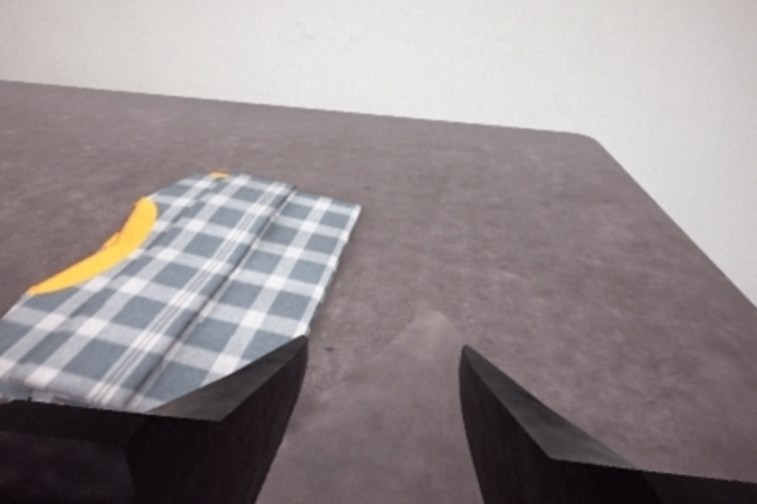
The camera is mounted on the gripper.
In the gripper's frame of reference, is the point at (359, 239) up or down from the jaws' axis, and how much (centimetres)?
It's 1.6 centimetres down in the gripper's frame.
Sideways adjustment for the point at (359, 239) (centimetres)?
I'd say 3.0 centimetres to the left.
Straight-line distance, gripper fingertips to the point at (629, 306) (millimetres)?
277 millimetres.
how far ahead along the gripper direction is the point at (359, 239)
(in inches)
Approx. 9.0 inches.
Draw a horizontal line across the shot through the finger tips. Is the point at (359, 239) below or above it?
The point at (359, 239) appears above the finger tips in the shot.
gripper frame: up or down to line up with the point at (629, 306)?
Shift down.
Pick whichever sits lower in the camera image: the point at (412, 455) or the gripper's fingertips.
The point at (412, 455) is lower in the camera image.
